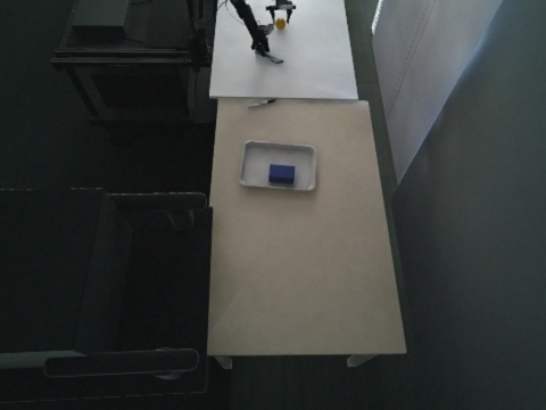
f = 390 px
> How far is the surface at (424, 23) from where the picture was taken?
The camera is 2.14 meters from the surface at (424, 23).
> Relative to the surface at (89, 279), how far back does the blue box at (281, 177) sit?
I'd say 0.50 meters.
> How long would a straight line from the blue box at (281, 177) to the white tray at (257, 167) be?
The distance is about 0.14 meters.
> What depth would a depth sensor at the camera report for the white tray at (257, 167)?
Estimated at 1.73 meters.
